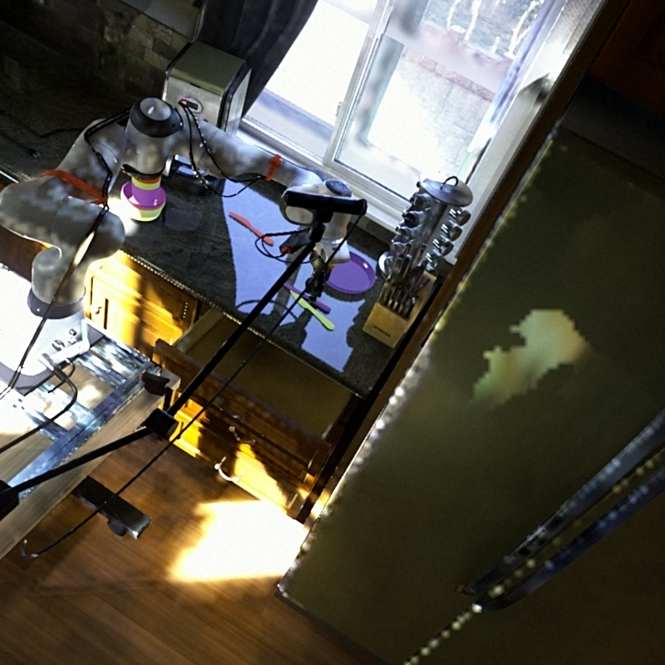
Now find how far the spot at [207, 358] is from the spot at [199, 439]. Give it in m. Number only.
Answer:
0.48
what depth is the spot at [418, 202] at
Give it in m. Number only.
Answer:
1.78
Compared to the spot at [313, 221], how much farther from the lens is the spot at [199, 439] in m? Number only.
Answer:
0.58
Which one's nearer, the spot at [157, 410] or the spot at [207, 358]?
Answer:
spot at [157, 410]
From the spot at [418, 202], how far is the spot at [157, 410] in m? Number only.
Answer:
0.98
Check whether the distance from the camera to the spot at [296, 435] exceeds 3 m. Answer yes or no.
Answer:
no
How far away does the spot at [259, 150] sit from the point where this was shot in m? Number only.
Answer:
1.64
